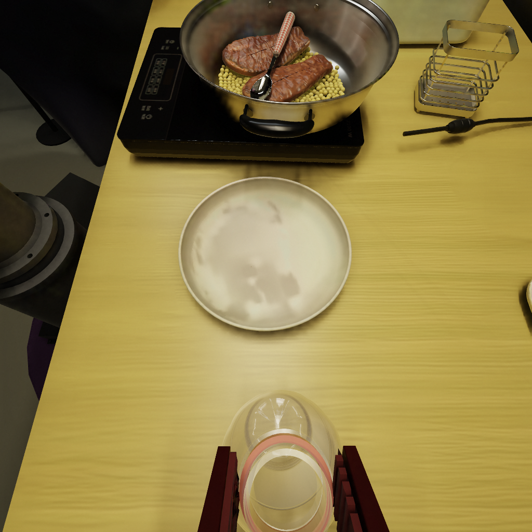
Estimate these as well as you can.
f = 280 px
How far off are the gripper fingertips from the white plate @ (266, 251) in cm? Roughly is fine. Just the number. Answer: 30
